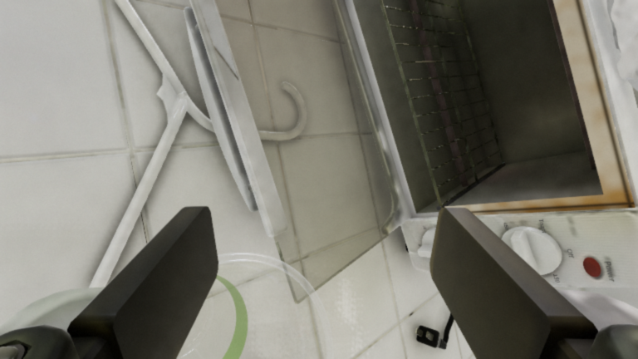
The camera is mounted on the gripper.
estimated depth of the plastic clothes hanger located at (169, 88): 20.2 cm.
point (546, 135) z-depth: 36.2 cm.
point (425, 186) distance from lens: 31.9 cm.
point (620, 152) observed depth: 17.5 cm.
